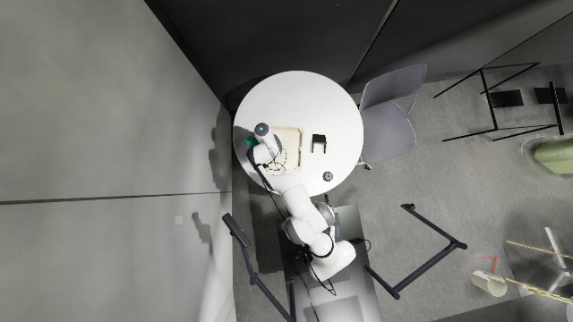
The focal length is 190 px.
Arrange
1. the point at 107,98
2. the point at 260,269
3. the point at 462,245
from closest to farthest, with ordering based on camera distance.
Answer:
the point at 107,98 < the point at 462,245 < the point at 260,269

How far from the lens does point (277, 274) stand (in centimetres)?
220.3

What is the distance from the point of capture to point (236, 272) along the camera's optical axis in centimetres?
220.2

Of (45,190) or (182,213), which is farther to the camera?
(182,213)

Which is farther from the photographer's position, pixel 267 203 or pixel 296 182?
pixel 267 203

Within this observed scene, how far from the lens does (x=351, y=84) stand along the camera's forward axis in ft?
7.417

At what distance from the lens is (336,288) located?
52.37 inches

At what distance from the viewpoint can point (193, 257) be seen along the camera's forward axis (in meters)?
1.315

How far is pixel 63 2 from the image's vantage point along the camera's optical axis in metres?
0.582

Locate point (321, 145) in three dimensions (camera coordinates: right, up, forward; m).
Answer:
(0.245, 0.109, 1.325)

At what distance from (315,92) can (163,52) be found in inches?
37.80

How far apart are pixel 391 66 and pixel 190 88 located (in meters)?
1.966

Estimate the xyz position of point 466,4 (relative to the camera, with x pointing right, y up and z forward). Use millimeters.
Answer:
(1278, 1113, 1355)

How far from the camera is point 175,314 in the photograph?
107.9cm

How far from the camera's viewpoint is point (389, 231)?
2281 millimetres

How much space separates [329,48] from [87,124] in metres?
1.672

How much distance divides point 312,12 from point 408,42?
3.193 ft
